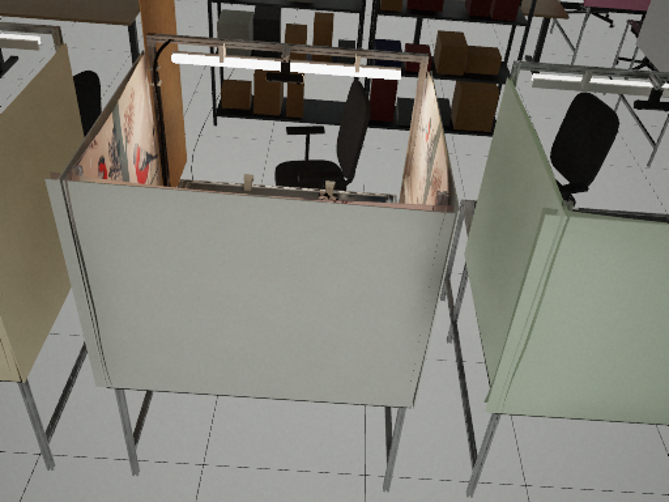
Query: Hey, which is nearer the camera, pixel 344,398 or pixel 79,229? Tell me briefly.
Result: That's pixel 79,229.
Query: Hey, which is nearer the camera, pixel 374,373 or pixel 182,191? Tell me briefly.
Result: That's pixel 182,191.
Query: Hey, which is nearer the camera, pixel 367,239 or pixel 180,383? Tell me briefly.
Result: That's pixel 367,239.
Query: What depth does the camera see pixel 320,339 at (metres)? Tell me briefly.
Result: Maybe 2.62 m.
